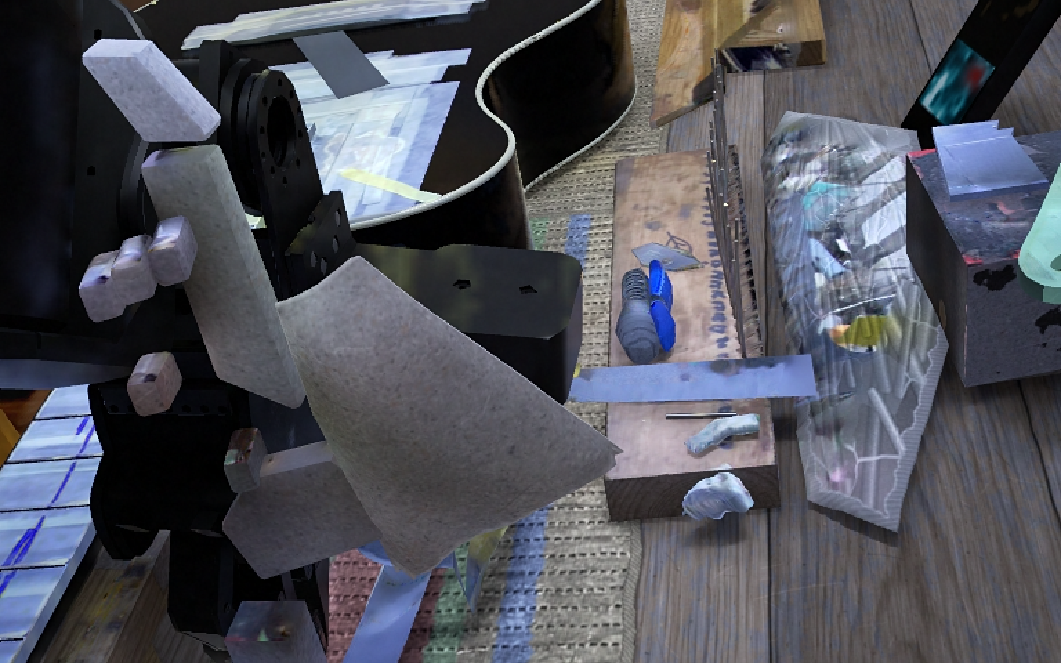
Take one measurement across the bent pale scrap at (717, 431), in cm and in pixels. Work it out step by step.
Real size ≈ 3.4 cm
Edges: (684, 444), (759, 416)
Size in the image = √((759 - 684)² + (444 - 416)²) = 80 px
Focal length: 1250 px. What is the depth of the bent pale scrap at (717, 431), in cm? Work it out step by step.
Depth = focal length · real size / size in the image = 1250 · 3.4 / 80 = 53.1 cm
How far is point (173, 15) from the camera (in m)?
0.919
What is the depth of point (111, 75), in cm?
26.8
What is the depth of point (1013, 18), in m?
0.690
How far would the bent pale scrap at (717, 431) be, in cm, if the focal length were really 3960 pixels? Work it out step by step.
Depth = focal length · real size / size in the image = 3960 · 3.4 / 80 = 168.3 cm
